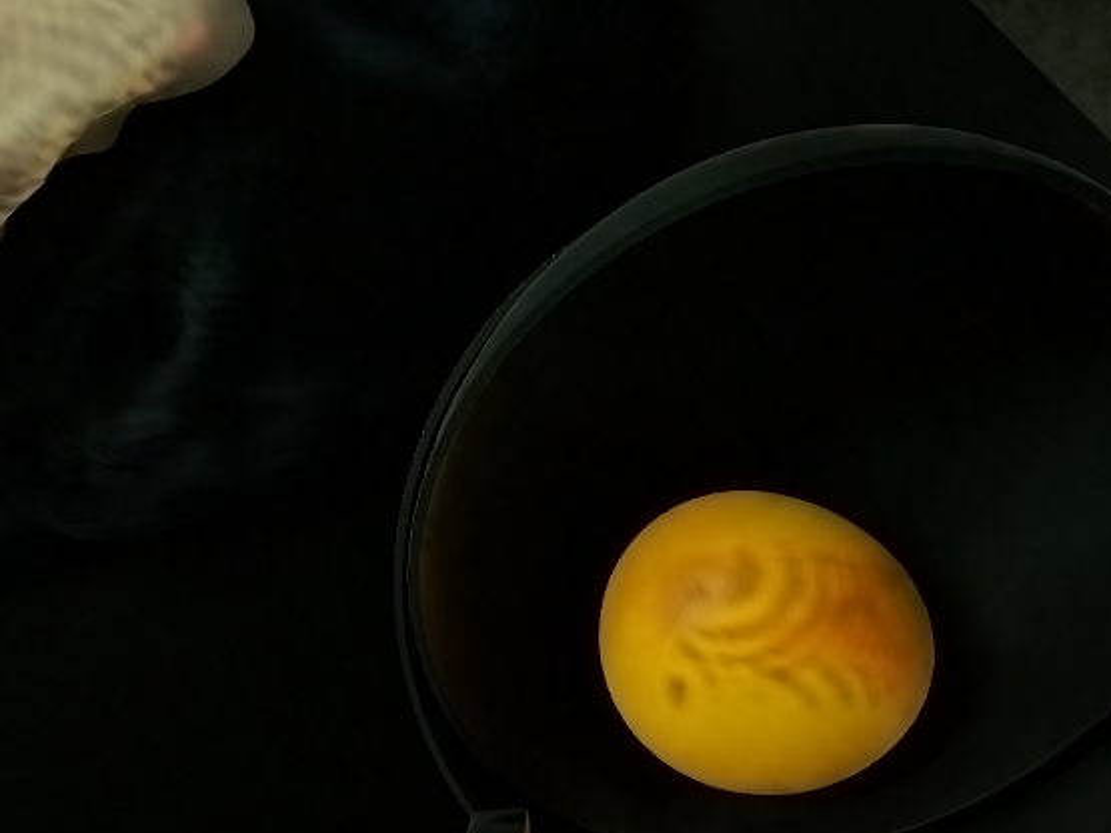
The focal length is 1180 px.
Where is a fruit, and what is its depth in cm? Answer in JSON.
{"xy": [767, 641], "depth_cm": 22.9}
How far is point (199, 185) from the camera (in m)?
0.211
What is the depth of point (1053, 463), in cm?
25.6
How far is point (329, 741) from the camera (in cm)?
30.5
